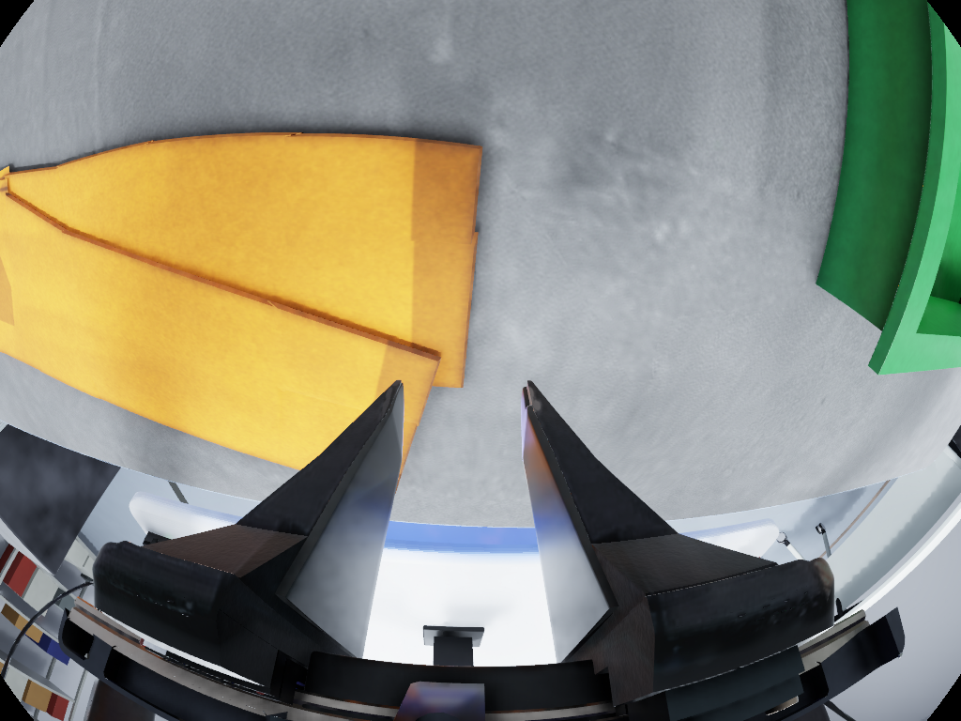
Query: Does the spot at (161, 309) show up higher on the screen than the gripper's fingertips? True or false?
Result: True.
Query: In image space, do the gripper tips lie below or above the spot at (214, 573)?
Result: Above.
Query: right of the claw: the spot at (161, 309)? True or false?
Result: False.
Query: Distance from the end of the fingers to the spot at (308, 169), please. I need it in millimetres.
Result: 105
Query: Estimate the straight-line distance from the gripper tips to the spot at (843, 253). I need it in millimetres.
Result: 206
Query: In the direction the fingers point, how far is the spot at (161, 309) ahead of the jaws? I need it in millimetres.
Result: 53
